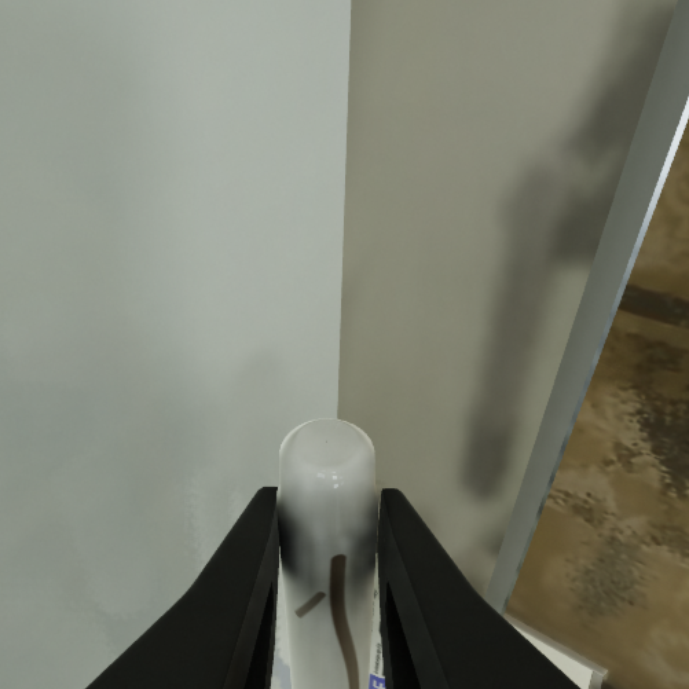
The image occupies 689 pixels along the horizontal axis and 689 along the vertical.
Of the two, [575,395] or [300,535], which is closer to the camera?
[300,535]

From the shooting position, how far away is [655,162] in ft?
0.327

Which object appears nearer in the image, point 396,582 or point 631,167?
point 396,582

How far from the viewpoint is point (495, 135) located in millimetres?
119

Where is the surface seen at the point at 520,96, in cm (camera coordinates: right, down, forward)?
(3.1, -4.4, 11.3)

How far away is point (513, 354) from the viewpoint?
14.5cm

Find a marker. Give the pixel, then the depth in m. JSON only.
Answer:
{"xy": [327, 450], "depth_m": 0.093}

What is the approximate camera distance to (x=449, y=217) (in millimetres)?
134

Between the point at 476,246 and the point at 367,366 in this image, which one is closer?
the point at 476,246

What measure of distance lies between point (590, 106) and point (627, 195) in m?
0.016

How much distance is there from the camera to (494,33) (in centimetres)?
11.0

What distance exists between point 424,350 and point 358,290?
2.2 cm

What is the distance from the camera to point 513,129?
4.62 inches

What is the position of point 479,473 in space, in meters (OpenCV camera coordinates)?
(0.036, 0.035, 0.173)

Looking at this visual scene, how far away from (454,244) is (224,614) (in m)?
0.092

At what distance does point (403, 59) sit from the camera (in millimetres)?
120

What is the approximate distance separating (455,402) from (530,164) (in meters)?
0.065

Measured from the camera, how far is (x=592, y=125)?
11.0 centimetres
